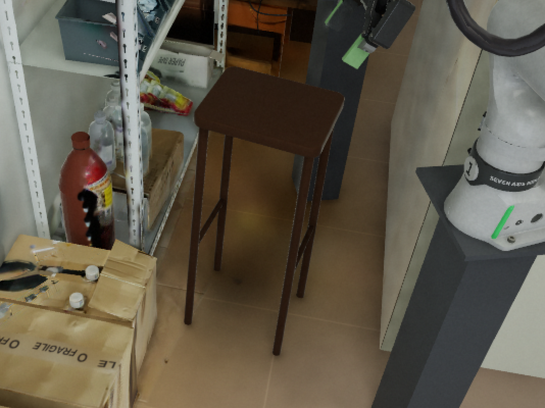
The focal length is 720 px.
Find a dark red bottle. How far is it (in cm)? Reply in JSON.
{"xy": [82, 198], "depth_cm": 190.7}
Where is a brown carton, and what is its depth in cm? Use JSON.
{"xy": [157, 182], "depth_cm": 221.2}
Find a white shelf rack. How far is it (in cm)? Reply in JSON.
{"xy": [48, 35], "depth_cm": 178.2}
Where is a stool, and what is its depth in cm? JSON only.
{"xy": [283, 113], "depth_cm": 162.3}
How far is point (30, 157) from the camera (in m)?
1.884
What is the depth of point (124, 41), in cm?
158.5
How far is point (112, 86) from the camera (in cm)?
221.0
